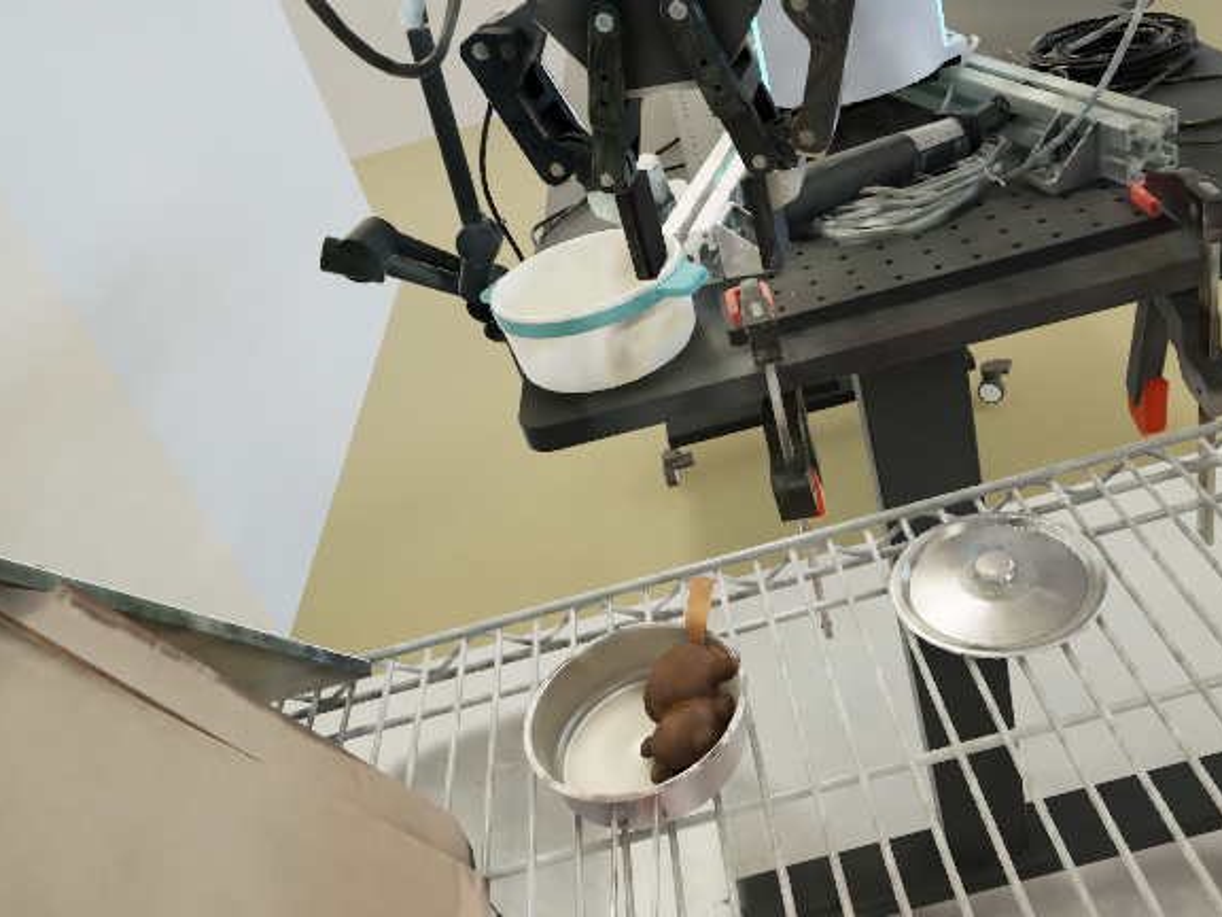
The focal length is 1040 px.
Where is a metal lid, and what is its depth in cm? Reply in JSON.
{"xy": [989, 601], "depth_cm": 47.5}
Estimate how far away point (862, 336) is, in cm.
63.7
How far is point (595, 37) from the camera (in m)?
0.344
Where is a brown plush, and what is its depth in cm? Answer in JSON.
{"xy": [679, 697], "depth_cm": 43.9}
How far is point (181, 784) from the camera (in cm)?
32.6
